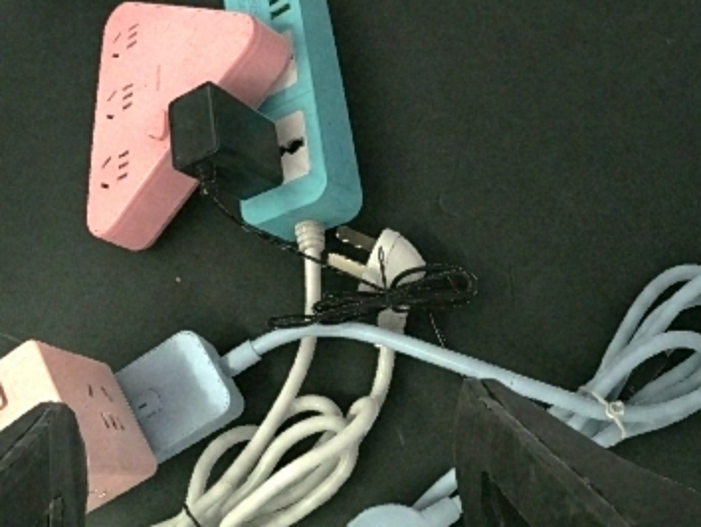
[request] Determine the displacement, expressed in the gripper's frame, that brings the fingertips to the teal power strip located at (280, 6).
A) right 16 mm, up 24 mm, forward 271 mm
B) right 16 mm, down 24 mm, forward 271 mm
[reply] A
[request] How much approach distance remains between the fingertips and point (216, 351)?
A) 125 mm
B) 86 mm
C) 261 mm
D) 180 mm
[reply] D
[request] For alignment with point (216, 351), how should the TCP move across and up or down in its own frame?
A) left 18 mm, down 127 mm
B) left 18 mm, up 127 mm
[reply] A
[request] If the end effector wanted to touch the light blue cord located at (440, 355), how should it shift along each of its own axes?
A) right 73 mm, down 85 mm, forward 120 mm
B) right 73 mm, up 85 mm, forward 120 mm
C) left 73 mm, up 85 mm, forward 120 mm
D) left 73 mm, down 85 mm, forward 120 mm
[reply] A
